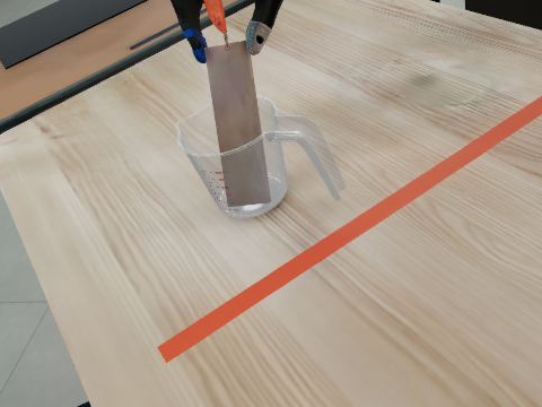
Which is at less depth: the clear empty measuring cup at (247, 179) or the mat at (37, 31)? clear empty measuring cup
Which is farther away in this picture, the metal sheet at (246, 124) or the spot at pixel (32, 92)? spot at pixel (32, 92)
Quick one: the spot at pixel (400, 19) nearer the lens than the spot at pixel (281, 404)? no
